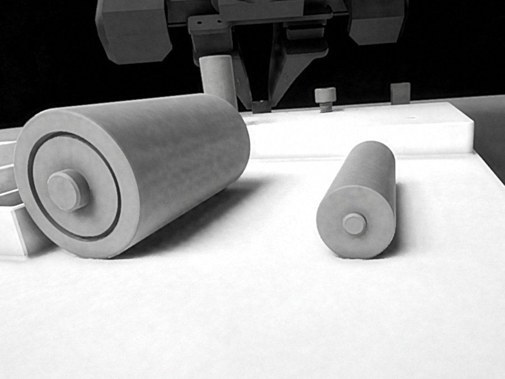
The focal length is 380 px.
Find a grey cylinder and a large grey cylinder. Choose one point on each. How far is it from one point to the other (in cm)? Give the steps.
Grey cylinder: pixel (361, 177), depth ≈ 7.3 cm
Large grey cylinder: pixel (118, 166), depth ≈ 7.4 cm
Gap in the image plane ≈ 4.8 cm
Depth gap = 7.4 − 7.3 = 0.1 cm
Distance = √(gap in the image plane² + depth gap²) = √(4.8² + 0.1²) = 4.8 cm
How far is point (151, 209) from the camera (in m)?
0.079
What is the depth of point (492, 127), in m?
0.265
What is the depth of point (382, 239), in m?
0.070
